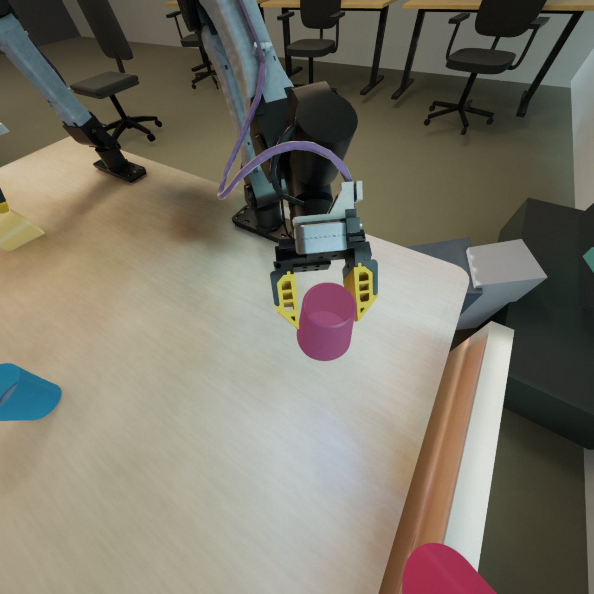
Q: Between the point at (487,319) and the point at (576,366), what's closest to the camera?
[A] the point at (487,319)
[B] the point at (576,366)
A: B
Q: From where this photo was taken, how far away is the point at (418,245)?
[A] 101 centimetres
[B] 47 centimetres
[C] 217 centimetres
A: A
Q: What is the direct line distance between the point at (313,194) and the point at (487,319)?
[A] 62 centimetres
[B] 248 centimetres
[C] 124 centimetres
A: C
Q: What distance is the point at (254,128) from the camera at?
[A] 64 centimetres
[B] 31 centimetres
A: B
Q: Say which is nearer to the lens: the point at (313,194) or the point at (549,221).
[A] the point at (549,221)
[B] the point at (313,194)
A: B
